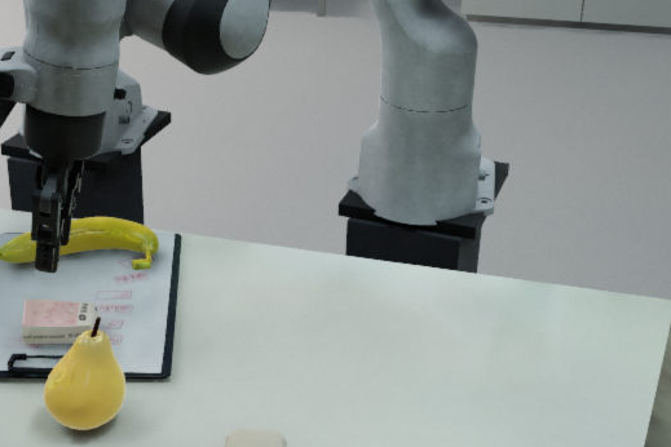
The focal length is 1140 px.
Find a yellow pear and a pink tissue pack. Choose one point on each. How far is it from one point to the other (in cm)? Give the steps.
Yellow pear: at (95, 364), depth ≈ 101.3 cm
Pink tissue pack: at (62, 318), depth ≈ 115.4 cm
Offset across the image ≈ 5.2 cm
Depth offset = 115.4 − 101.3 = 14.1 cm
Distance = √(offset across the image² + depth offset²) = √(5.2² + 14.1²) = 15.0 cm
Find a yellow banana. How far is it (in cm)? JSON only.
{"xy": [127, 235], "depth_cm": 132.3}
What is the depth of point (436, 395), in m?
1.077
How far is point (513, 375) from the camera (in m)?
1.104
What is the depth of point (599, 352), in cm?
113.7
